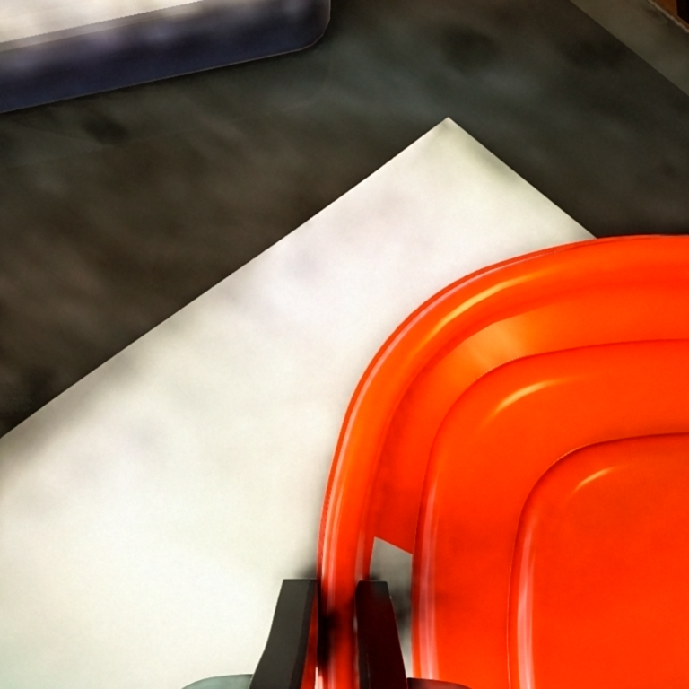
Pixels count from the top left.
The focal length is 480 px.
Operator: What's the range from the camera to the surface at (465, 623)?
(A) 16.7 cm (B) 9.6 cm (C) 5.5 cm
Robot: (B)
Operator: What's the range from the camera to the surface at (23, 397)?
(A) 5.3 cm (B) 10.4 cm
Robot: (B)
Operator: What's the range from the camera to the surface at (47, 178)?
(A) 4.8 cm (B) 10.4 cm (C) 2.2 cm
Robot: (B)
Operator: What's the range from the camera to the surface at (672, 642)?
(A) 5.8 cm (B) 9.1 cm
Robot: (B)
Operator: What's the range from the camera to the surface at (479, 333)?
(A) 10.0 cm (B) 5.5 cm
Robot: (A)
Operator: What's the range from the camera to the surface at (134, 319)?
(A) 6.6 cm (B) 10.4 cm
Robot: (B)
